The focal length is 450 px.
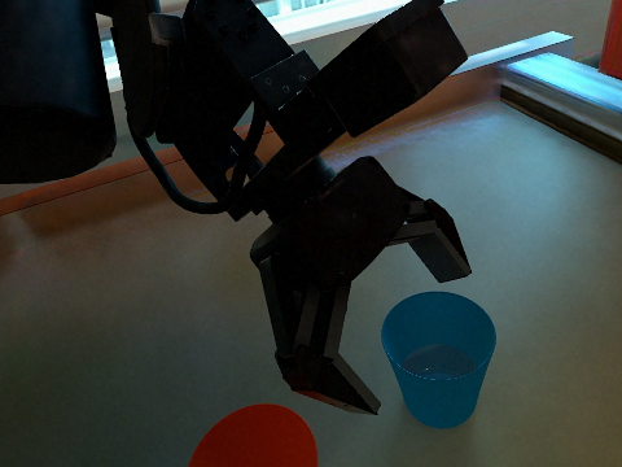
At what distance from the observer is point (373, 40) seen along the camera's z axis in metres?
0.15

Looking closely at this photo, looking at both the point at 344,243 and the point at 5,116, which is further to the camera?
the point at 344,243

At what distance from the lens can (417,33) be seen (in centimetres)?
15.4

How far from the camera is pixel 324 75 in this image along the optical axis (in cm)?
16.8

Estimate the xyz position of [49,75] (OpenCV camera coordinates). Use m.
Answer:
(-0.103, -0.062, 0.186)

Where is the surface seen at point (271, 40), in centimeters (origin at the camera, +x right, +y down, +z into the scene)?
(-1.9, -9.3, 22.1)

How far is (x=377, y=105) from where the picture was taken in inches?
6.36

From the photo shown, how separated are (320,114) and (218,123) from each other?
101 mm

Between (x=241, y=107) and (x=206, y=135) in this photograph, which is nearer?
(x=241, y=107)

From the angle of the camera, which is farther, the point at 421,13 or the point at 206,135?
the point at 206,135

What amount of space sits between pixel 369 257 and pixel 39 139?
15.9 centimetres

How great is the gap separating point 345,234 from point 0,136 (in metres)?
0.15

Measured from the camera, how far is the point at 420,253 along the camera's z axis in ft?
1.01

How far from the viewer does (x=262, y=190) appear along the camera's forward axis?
246 millimetres

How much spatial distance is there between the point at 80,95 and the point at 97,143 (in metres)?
0.02

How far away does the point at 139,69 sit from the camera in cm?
23.8

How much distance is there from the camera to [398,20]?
0.15 m
